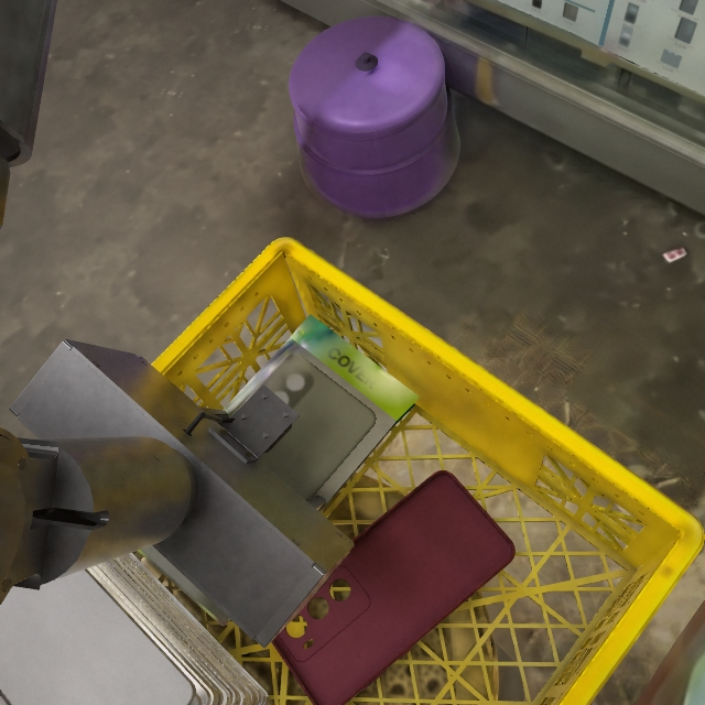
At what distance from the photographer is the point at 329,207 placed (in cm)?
150.7

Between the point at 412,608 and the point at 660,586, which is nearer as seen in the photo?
the point at 660,586

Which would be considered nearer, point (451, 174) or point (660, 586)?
point (660, 586)

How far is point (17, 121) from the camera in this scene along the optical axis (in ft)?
0.730

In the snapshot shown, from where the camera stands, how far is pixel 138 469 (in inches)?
10.96

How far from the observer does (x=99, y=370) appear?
356 mm

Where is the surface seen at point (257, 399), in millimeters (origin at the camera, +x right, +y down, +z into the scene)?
(-53, 26, 423)

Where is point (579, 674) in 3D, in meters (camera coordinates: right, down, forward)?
(0.114, 0.162, 0.382)

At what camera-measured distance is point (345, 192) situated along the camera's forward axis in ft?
4.707

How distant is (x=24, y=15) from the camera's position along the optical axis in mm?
222

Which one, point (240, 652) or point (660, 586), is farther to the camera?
point (240, 652)

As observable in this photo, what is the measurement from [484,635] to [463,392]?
16.1 centimetres

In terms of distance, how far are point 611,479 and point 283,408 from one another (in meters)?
0.186

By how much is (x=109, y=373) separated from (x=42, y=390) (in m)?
0.032

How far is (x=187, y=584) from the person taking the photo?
1.598 feet

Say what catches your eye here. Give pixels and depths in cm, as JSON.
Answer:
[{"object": "maroon phone case", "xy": [391, 600], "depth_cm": 51.0}, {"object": "purple plastic bucket", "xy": [350, 88], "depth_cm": 131.2}, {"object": "yellow plastic crate", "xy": [464, 388], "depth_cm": 47.1}, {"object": "thin rectangular slab", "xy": [214, 702], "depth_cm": 41.2}]

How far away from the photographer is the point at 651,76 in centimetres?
111.6

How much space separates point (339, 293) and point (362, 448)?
106mm
